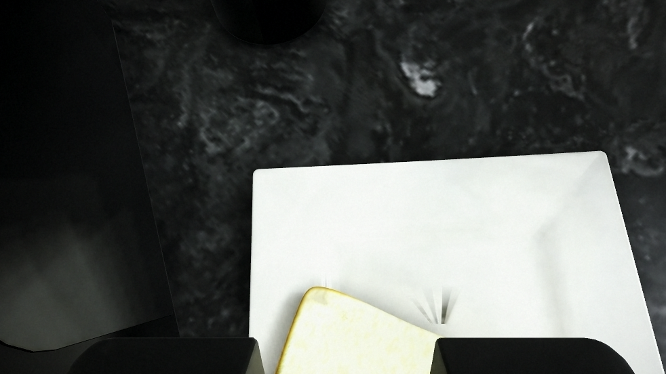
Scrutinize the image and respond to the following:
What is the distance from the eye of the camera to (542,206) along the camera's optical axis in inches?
9.19

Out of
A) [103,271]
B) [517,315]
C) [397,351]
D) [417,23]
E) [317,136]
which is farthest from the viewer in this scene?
[417,23]

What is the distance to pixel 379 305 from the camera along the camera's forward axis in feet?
0.75

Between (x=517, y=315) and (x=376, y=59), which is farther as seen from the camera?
(x=376, y=59)

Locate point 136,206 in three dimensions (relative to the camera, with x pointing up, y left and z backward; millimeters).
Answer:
(-9, 88, -211)

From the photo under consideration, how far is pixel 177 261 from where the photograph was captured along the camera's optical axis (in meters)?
0.25

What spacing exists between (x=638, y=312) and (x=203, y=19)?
0.963ft

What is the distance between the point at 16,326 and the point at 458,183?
0.19 meters

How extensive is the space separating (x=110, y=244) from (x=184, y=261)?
0.08m

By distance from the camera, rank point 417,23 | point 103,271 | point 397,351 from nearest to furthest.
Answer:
point 103,271 → point 397,351 → point 417,23

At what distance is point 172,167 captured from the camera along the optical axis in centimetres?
26.7

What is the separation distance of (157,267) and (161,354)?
0.17m

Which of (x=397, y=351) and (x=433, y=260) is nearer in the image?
(x=397, y=351)

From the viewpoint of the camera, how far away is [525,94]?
27.3cm

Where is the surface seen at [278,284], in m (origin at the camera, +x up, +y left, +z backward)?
(-0.047, 0.026, -0.224)

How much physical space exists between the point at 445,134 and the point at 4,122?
20.7 centimetres

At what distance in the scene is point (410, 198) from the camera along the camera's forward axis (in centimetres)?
23.7

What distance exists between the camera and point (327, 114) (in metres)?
0.28

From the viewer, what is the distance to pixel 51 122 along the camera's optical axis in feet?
0.52

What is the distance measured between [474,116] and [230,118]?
143 mm

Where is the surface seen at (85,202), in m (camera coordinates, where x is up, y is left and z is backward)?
(-0.005, 0.086, -0.162)

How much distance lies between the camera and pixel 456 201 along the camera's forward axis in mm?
236

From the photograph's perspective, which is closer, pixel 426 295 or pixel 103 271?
pixel 103 271
